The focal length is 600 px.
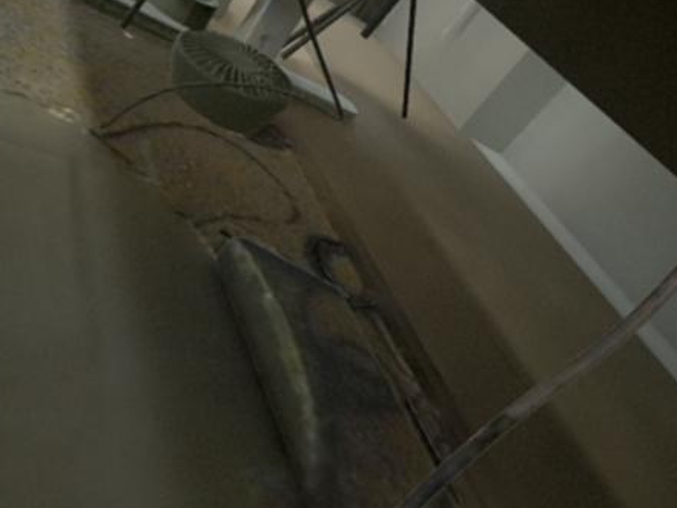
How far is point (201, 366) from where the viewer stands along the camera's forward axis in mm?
563

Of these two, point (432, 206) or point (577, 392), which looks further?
point (432, 206)

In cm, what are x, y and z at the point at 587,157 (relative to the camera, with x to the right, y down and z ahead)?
(86.3, -33.6, 208.7)

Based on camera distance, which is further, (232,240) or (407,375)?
(407,375)

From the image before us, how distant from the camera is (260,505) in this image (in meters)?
0.492

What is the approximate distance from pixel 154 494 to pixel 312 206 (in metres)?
0.583

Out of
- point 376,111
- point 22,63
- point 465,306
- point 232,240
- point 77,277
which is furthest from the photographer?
point 376,111

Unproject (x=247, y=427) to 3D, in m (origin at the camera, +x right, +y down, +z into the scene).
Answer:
(-0.082, 0.157, 0.544)

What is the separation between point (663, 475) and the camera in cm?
104.9

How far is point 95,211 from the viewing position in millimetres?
628

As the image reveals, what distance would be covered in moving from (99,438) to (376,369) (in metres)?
0.294

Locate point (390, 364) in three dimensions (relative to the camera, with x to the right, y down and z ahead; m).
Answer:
(0.066, 0.141, 0.766)

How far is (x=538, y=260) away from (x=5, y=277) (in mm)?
1317

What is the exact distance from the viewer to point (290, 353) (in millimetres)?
575

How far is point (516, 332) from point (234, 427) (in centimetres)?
70.9

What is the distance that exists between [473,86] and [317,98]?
3.373 feet

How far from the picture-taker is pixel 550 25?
3.779 ft

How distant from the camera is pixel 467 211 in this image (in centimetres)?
147.8

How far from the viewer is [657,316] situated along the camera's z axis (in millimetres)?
1835

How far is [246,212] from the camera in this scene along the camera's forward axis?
0.817m

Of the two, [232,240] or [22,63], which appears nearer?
[232,240]

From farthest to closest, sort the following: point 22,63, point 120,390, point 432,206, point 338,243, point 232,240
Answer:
point 432,206, point 338,243, point 22,63, point 232,240, point 120,390
